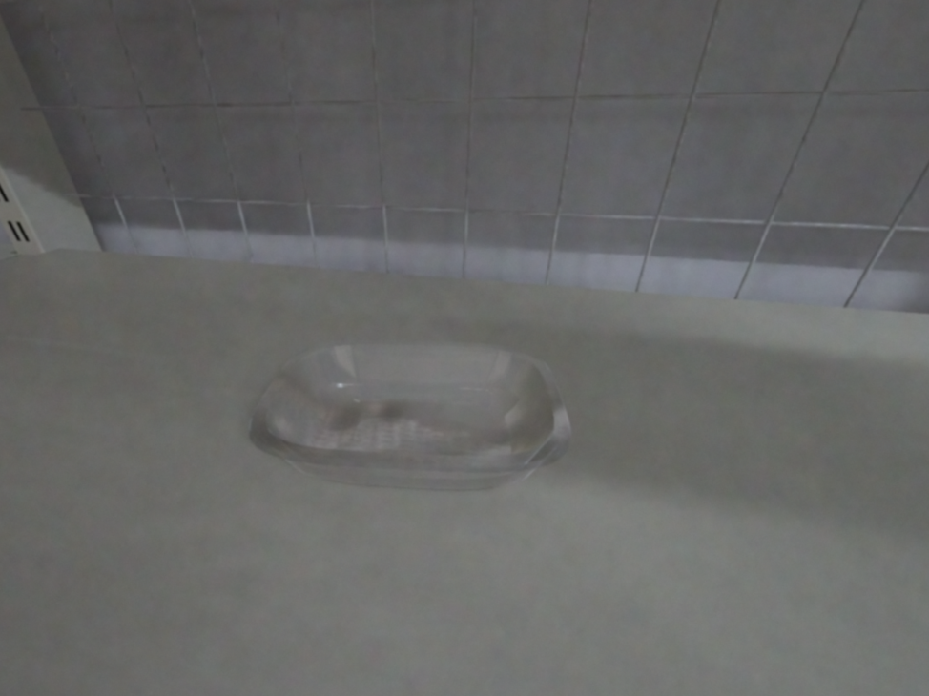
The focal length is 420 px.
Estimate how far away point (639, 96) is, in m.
0.24
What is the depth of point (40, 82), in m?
0.36
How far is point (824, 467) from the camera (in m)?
0.14
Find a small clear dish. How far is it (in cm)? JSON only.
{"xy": [506, 425], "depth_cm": 15.9}
